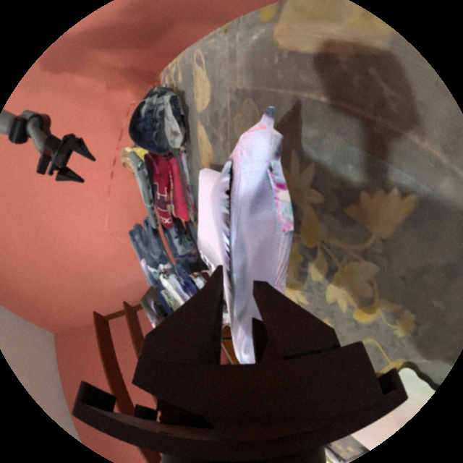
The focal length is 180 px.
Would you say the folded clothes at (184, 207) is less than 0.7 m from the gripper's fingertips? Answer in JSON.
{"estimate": true}

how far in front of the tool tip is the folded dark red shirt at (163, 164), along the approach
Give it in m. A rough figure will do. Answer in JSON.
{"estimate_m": 0.30}

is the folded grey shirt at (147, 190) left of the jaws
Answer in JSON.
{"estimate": true}

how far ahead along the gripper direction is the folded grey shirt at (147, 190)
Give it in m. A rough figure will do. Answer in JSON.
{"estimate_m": 0.29}

